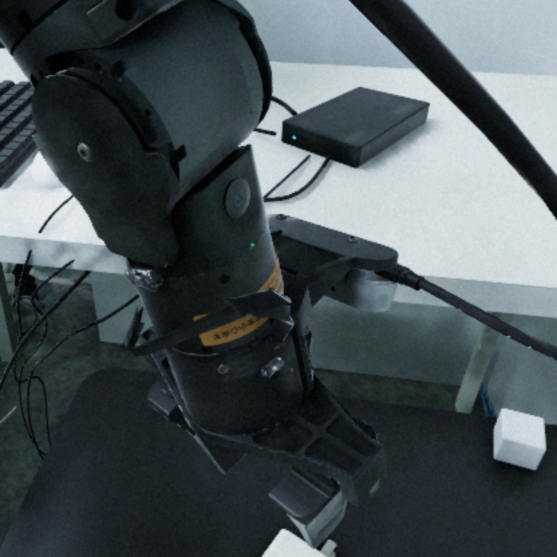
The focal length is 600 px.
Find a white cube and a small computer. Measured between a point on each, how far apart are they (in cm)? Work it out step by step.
White cube: at (525, 451), depth ≈ 47.0 cm
Small computer: at (376, 125), depth ≈ 73.5 cm
Offset in the image plane ≈ 31.9 cm
Depth offset = 73.5 - 47.0 = 26.5 cm
Distance = √(offset in the image plane² + depth offset²) = √(31.9² + 26.5²) = 41.5 cm
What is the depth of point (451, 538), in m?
0.433
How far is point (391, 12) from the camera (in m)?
0.079
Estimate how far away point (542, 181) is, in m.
0.091
